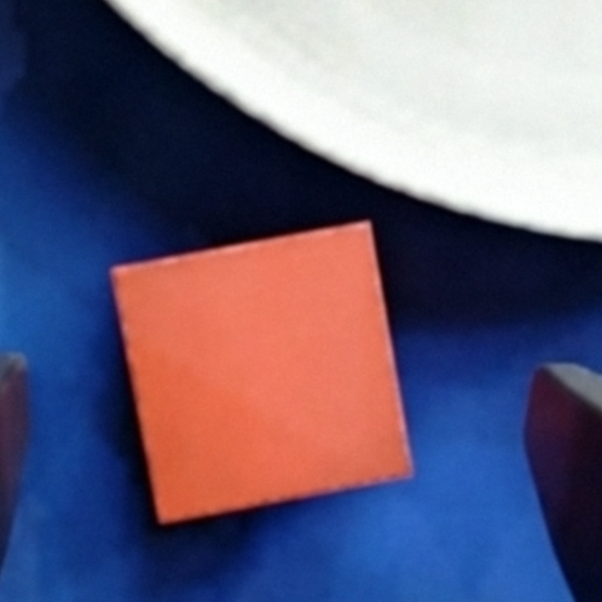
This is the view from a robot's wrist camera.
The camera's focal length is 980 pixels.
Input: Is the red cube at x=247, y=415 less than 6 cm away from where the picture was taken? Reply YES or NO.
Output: NO
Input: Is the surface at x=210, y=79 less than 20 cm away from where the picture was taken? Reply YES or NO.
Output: YES
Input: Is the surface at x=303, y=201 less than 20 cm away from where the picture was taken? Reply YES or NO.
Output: YES
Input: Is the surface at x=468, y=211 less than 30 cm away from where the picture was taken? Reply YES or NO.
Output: YES
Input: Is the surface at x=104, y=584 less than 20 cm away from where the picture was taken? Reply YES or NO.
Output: YES
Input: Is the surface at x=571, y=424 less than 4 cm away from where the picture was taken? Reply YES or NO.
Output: NO
